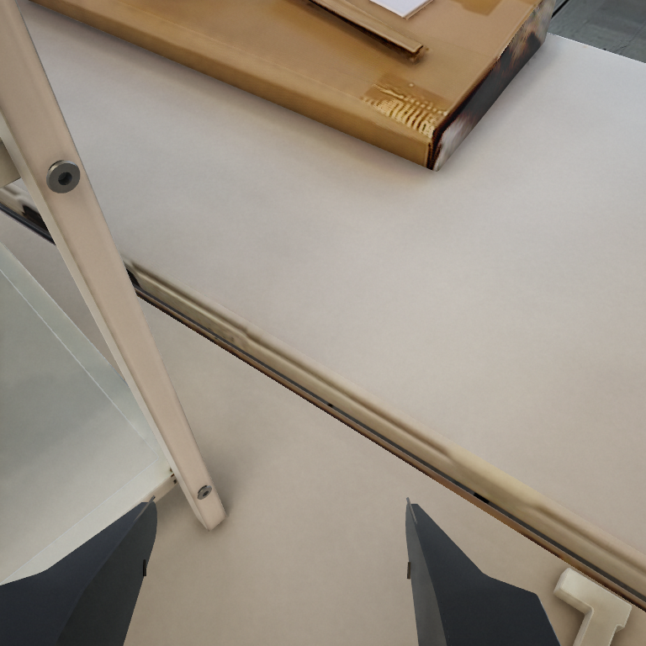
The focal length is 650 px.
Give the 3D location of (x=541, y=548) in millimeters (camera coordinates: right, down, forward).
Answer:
(149, 154, 443)

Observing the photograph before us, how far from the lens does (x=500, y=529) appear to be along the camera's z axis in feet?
1.478

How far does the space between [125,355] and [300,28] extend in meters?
0.586

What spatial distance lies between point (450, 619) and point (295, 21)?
2.549ft

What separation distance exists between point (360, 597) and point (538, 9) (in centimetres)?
66.3

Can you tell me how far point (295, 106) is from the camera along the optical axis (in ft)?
2.421

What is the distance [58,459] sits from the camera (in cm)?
41.2

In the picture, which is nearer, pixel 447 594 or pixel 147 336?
pixel 447 594

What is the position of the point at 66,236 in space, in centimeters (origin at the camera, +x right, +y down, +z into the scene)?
(-8.7, -2.9, 21.8)

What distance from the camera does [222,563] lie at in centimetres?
44.0

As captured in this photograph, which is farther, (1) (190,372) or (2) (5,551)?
(1) (190,372)

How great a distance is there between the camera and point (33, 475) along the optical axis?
1.333 ft

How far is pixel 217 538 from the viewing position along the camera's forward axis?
45.0 cm

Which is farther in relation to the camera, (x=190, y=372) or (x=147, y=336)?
(x=190, y=372)

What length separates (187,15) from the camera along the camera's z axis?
0.768 meters

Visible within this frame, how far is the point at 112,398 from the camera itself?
1.433ft

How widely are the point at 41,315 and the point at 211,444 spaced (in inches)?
6.24
